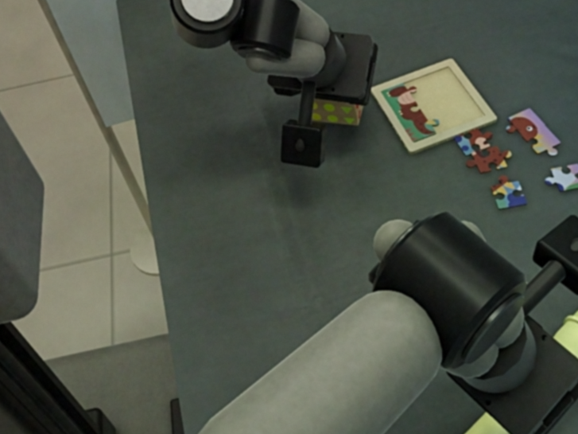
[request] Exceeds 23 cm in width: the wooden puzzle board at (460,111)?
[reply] nope
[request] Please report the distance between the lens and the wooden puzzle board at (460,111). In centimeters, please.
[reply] Estimated at 93.4 cm.
